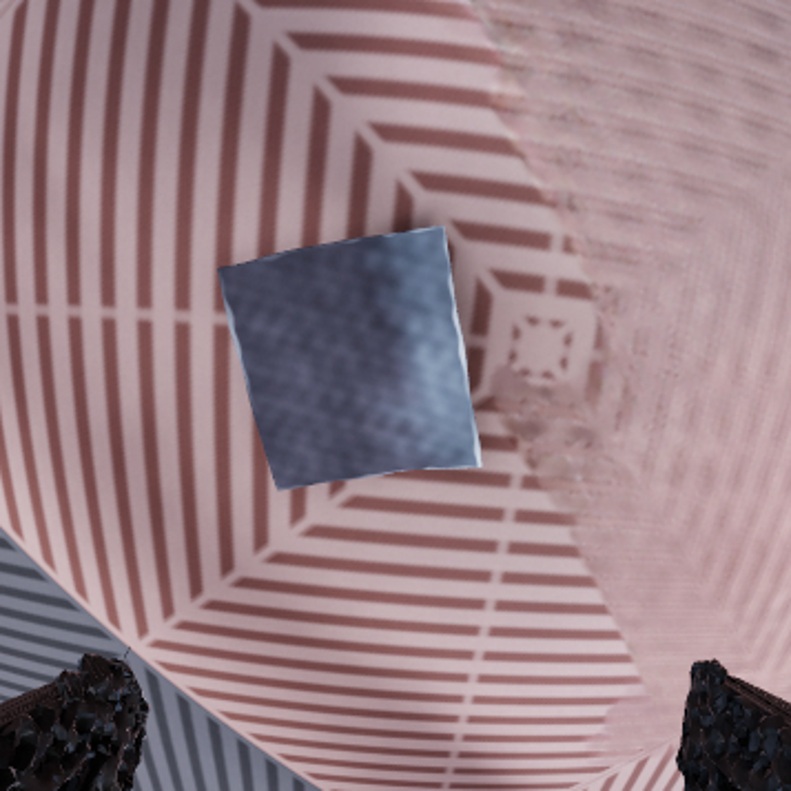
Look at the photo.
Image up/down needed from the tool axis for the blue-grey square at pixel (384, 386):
Up.
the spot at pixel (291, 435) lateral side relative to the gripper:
Left.
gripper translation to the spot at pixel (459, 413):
13 mm right, 17 mm up and 106 mm forward.
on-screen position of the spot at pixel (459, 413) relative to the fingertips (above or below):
Above.
